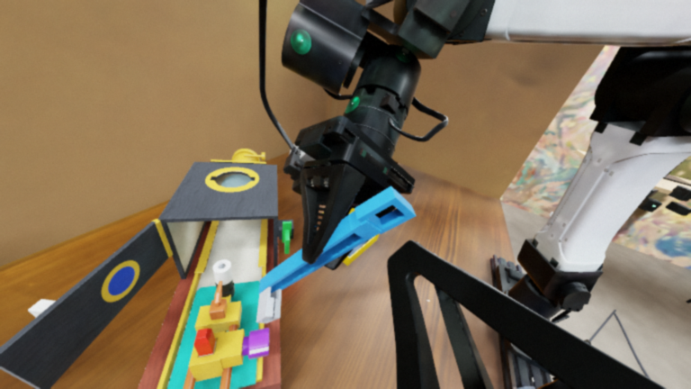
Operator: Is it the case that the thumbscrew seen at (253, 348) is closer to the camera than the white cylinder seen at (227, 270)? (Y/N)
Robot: Y.
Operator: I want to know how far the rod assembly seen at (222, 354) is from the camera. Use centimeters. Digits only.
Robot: 21.0
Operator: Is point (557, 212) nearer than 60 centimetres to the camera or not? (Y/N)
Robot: Y.
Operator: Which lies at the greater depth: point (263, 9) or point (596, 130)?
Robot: point (596, 130)
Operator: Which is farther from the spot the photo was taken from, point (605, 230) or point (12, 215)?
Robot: point (12, 215)
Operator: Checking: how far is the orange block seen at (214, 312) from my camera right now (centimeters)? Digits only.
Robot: 24.2
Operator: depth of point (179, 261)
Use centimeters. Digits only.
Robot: 30.0
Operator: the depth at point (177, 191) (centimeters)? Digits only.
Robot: 30.2
